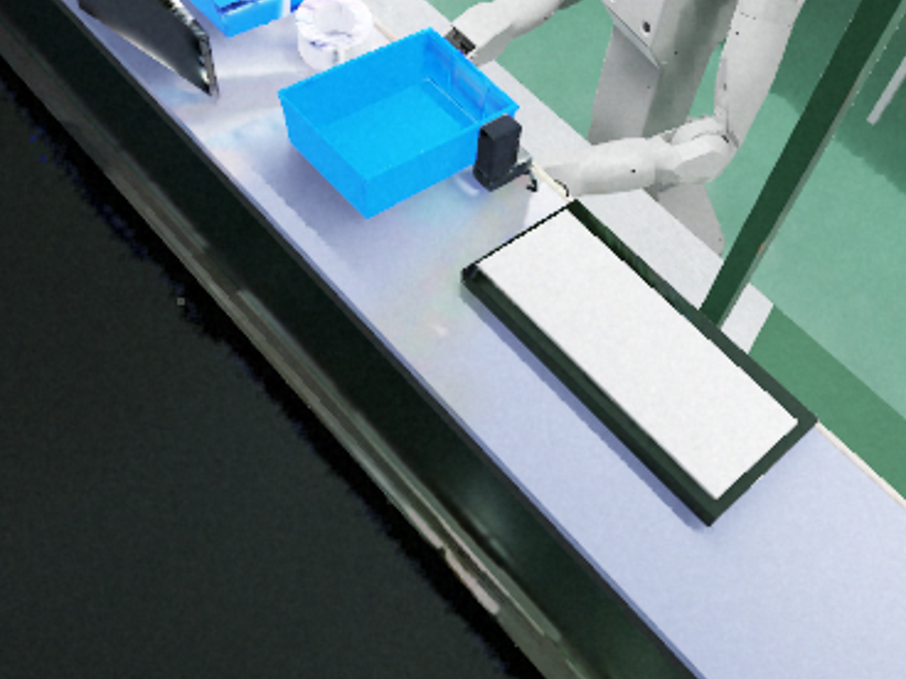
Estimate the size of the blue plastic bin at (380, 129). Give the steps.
Real size ≈ 33.1 cm
Edges: (310, 162), (482, 72)
Size in pixels = sqrt((482 - 310)^2 + (162 - 72)^2) = 194 px
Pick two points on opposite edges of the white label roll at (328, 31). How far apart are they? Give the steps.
Real size ≈ 12.6 cm
Edges: (298, 31), (371, 31)
Size in pixels = 371 - 298 = 73 px
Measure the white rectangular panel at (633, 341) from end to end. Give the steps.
Real size ≈ 50.1 cm
Edges: (524, 234), (755, 461)
Size in pixels = sqrt((755 - 524)^2 + (461 - 234)^2) = 324 px
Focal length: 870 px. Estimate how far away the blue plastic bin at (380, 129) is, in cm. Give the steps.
Distance = focal length * real size / size in pixels = 870 * 33.1 / 194 = 148.4 cm
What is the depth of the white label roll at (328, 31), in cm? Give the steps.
Distance = focal length * real size / size in pixels = 870 * 12.6 / 73 = 150.2 cm
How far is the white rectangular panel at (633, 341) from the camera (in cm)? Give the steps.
Distance = focal length * real size / size in pixels = 870 * 50.1 / 324 = 134.5 cm
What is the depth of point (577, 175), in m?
1.739
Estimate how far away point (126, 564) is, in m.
1.455
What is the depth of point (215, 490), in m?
1.546
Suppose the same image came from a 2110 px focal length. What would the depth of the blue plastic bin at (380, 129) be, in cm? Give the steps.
Distance = focal length * real size / size in pixels = 2110 * 33.1 / 194 = 360.0 cm
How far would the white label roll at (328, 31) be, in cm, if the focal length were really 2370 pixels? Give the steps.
Distance = focal length * real size / size in pixels = 2370 * 12.6 / 73 = 409.1 cm
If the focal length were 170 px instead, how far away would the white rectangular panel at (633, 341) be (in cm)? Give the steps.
Distance = focal length * real size / size in pixels = 170 * 50.1 / 324 = 26.3 cm
